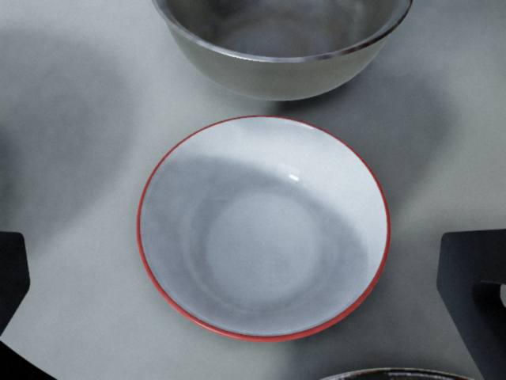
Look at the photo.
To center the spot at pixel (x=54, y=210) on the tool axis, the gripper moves 82 mm to the left and 10 mm down.
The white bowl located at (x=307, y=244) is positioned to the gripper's right.
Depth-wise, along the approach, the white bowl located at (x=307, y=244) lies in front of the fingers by 60 mm.
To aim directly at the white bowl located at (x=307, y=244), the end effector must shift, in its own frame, down.
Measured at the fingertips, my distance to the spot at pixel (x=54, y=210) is 113 mm.
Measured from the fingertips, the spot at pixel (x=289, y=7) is 193 mm away.
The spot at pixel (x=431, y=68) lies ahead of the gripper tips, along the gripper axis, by 141 mm.
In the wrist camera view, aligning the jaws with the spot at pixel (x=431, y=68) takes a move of 105 mm to the right and 54 mm up.
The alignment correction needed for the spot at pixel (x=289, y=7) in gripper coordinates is 27 mm to the right and 91 mm up.
